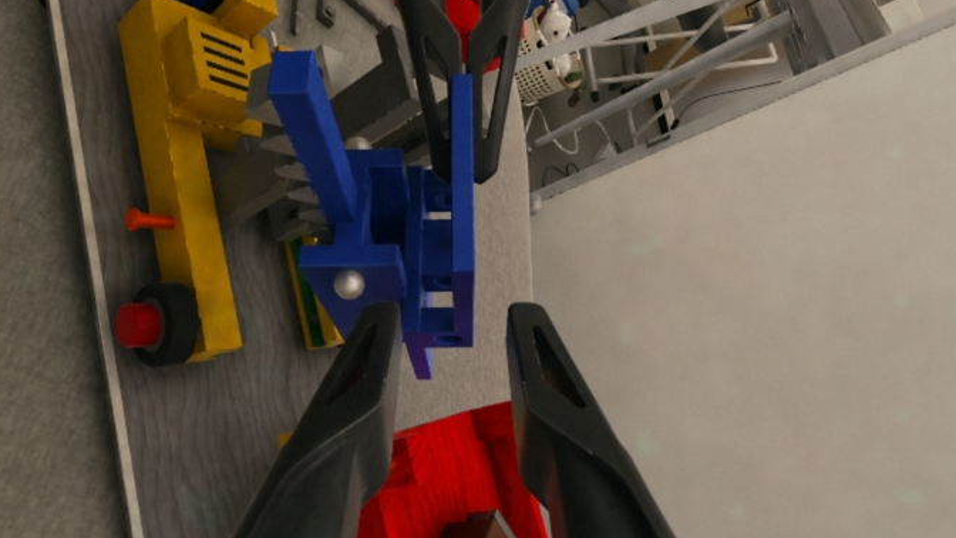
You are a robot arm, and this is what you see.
1. What's the z-distance of the wheel at (154, 325) from the camera?
about 200 millimetres
2. my fingertips and the chassis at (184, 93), less than 73 millimetres apart? (yes/no)
no
3. In order to align with the spot at pixel (177, 4), should the arm translate left or right?
left
4. To get my fingers lined up with the wheel at (154, 325), which way and how far do I move sideways?
100 millimetres left
